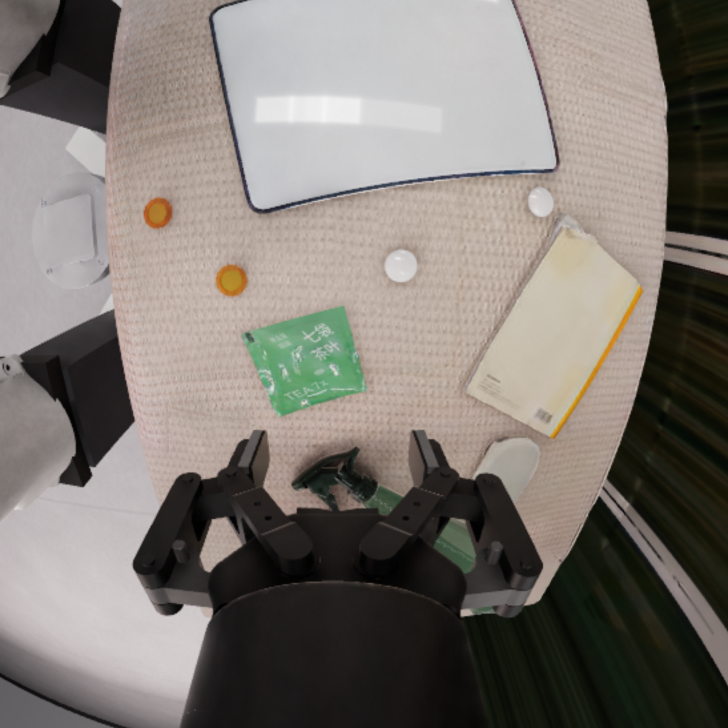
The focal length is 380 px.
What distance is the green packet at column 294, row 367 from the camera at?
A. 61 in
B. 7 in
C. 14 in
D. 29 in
C
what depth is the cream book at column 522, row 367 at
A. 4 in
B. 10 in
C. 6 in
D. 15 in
D
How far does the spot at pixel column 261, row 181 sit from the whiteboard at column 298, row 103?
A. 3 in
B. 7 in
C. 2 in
A
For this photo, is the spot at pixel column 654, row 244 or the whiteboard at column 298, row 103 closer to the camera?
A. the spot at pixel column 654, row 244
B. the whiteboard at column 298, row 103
B
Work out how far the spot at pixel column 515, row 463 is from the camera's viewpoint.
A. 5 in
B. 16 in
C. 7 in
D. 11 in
B
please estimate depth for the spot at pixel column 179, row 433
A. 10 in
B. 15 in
B
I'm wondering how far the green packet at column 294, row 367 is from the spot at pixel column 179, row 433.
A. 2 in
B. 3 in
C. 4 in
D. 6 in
D
